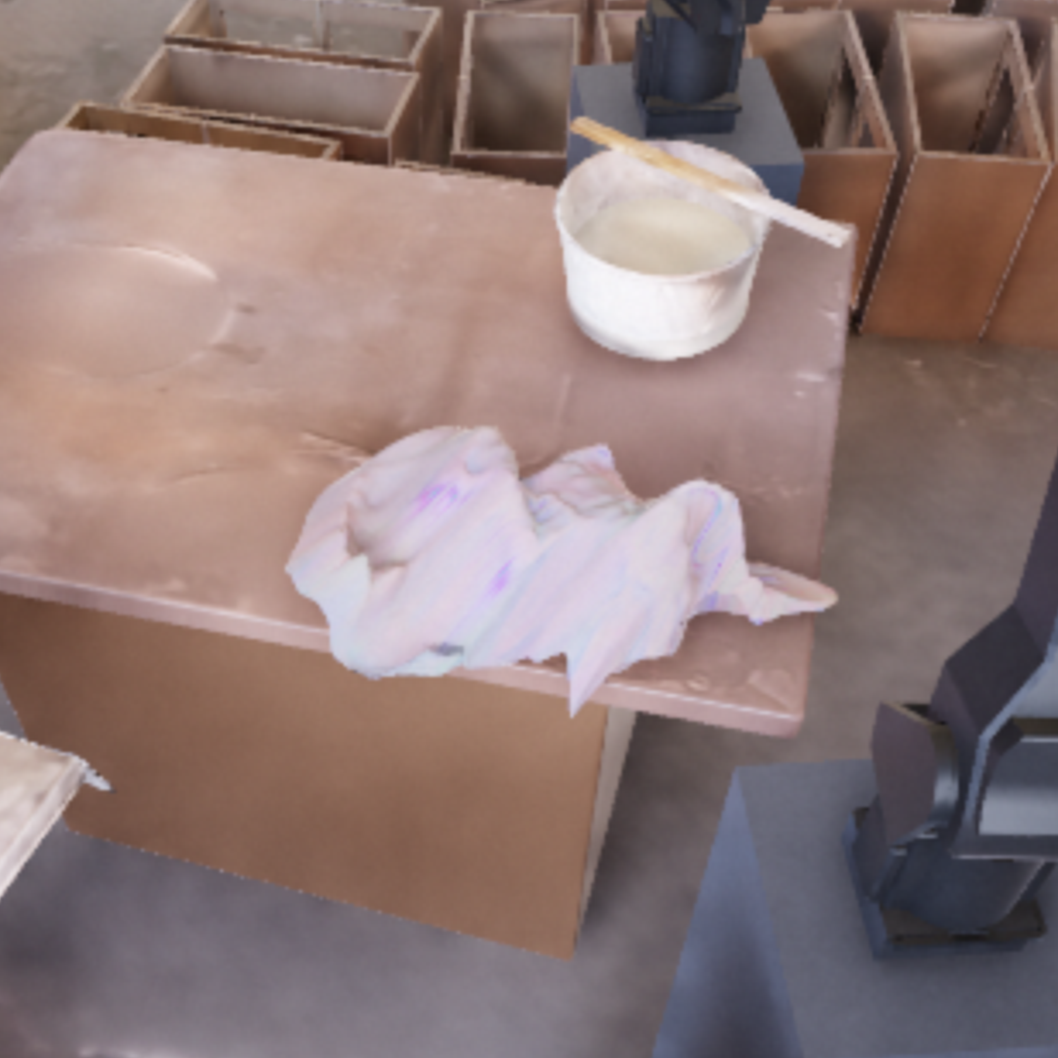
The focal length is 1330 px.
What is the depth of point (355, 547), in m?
0.635
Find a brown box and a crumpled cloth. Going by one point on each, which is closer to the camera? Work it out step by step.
Brown box: at (946, 290), depth ~ 132.1 cm
Crumpled cloth: at (407, 589), depth ~ 63.2 cm
Depths: 63.2 < 132.1
Closer: crumpled cloth
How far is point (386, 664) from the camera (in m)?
0.638
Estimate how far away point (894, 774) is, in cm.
48.8
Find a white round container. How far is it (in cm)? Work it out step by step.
Location: (640, 286)
Edges: (556, 225), (744, 306)
Apparent size = sqrt((744 - 556)**2 + (306 - 225)**2) = 205 px
Physical size ~ 11.8 cm
Distance = focal length * physical size / apparent size = 1330 * 11.8 / 205 = 76.6 cm
